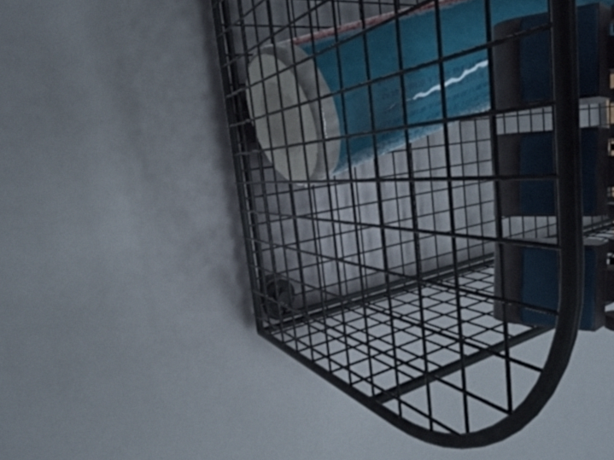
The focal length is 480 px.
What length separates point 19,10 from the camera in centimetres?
18.1

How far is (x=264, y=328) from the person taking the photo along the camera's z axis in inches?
9.08

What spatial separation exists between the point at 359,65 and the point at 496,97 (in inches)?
2.26

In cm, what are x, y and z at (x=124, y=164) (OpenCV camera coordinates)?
(-7.7, -2.8, 20.3)

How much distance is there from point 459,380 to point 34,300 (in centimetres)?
25.1

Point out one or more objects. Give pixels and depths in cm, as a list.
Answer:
- black wire basket (571, 188): 8.2 cm

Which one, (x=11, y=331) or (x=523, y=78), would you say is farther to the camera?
(x=11, y=331)

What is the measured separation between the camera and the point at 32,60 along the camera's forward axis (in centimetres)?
18.4

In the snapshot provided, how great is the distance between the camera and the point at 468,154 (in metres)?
0.30

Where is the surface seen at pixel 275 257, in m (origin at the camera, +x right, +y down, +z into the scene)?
(-0.016, 0.014, 0.241)

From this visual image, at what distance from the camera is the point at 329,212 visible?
0.25m

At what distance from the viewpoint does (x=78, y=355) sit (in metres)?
0.20

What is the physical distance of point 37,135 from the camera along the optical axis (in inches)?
7.36

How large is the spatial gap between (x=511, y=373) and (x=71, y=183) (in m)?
0.30

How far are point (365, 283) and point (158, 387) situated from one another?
0.12 metres

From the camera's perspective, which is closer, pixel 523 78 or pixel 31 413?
pixel 523 78

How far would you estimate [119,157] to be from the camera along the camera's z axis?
20.2cm

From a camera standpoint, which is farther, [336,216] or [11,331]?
[336,216]
